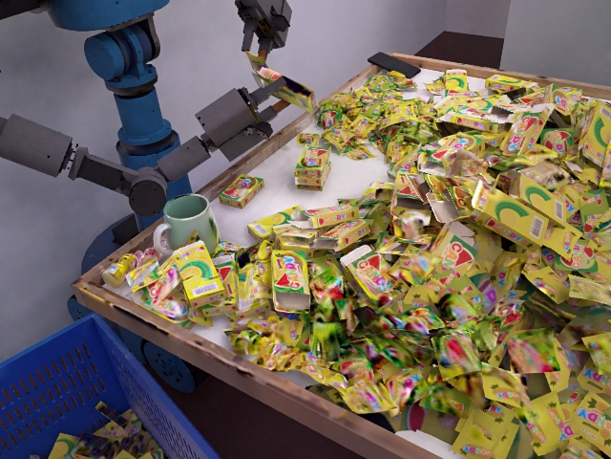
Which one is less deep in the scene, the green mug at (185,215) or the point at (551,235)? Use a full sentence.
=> For the green mug at (185,215) versus the point at (551,235), closer to the camera is the point at (551,235).
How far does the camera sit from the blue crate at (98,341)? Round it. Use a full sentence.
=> The camera is separated from the blue crate at (98,341) by 127cm.
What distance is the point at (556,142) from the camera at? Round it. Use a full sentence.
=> Along the camera's viewing axis, the point at (556,142) is 96cm out.
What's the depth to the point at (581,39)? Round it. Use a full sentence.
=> Along the camera's viewing axis, the point at (581,39) is 233cm out.
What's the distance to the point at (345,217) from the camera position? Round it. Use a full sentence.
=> From the lens, the point at (345,217) is about 95cm away.
